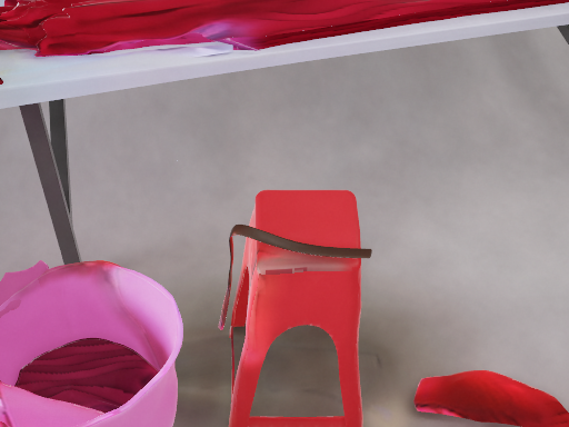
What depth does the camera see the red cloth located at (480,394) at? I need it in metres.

2.15

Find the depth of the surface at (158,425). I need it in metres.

1.91

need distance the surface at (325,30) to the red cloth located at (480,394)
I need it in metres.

0.88

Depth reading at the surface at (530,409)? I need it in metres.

2.15

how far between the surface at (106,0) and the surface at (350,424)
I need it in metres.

1.03

